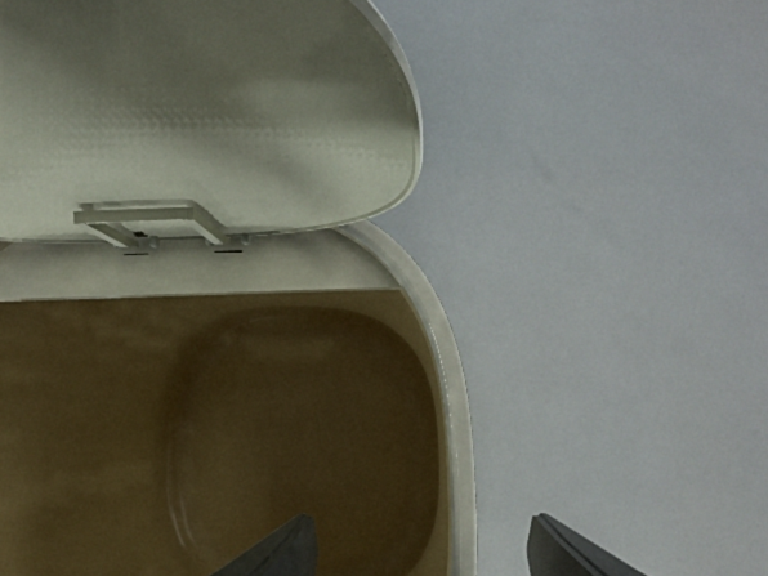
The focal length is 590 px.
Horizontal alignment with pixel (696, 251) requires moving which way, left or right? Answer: right
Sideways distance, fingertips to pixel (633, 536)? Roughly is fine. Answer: right: 9 cm
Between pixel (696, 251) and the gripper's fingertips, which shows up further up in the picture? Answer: pixel (696, 251)
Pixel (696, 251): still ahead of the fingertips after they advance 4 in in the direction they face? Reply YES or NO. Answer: YES
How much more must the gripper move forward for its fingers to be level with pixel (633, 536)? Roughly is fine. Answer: 8 cm
